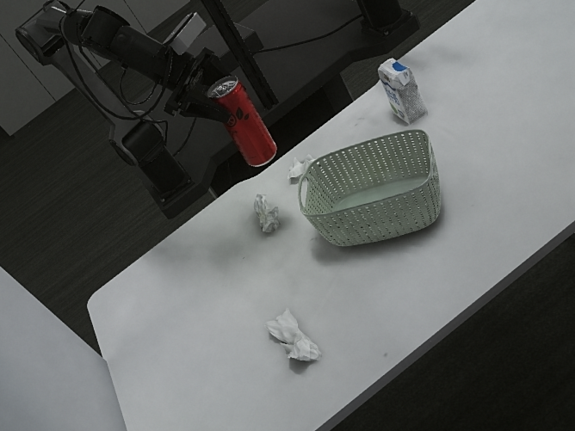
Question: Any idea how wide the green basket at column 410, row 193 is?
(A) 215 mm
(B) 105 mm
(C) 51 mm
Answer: (A) 215 mm

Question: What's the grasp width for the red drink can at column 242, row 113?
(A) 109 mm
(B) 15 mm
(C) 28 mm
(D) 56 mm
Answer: (D) 56 mm

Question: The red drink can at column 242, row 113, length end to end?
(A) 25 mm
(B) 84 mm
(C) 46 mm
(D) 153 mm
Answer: (D) 153 mm

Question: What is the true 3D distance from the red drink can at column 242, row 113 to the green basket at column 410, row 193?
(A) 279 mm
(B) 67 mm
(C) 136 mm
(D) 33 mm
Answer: (A) 279 mm

